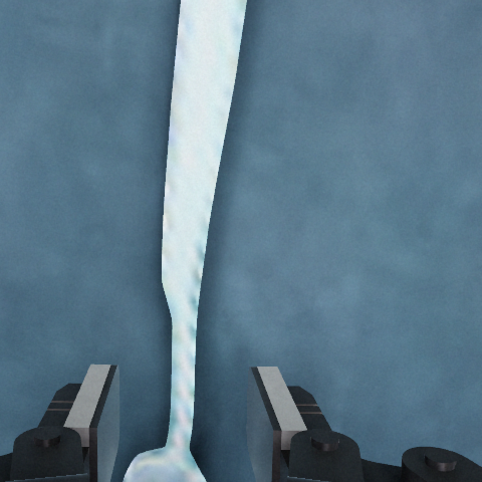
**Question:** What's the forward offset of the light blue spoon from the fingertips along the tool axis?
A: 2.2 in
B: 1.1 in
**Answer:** B

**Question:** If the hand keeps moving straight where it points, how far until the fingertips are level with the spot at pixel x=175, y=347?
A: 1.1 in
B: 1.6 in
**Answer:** A

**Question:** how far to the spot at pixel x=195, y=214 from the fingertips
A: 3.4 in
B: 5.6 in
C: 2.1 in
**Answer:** C

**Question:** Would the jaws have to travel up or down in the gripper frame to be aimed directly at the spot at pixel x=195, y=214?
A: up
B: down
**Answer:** A

